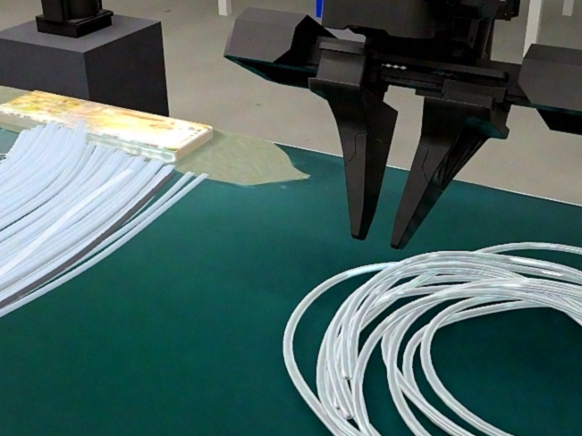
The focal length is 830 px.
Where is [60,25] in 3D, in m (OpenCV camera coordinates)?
(-0.259, -0.216, 0.942)

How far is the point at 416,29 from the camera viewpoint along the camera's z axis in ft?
1.070

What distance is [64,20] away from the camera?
93.6 cm

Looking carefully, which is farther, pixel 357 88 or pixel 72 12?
pixel 72 12

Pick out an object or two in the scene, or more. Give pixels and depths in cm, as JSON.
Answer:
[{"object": "long white strand", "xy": [398, 313], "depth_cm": 42.5}]

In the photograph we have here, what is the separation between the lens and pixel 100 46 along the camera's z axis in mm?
914

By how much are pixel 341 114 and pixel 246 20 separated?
67 millimetres

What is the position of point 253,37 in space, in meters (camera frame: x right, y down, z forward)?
(-0.018, -0.087, 0.406)

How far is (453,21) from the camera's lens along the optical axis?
355 millimetres

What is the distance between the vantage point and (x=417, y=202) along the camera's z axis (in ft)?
1.267

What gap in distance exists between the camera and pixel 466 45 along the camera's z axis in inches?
14.38

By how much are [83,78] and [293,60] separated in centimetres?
53.8

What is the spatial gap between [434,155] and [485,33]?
63 millimetres

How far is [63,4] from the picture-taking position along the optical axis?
0.928 metres

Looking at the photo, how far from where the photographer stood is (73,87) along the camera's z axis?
920 millimetres

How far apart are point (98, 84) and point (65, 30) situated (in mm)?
77

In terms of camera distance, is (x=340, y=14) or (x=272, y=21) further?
(x=272, y=21)

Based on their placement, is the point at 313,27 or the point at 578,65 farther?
the point at 313,27
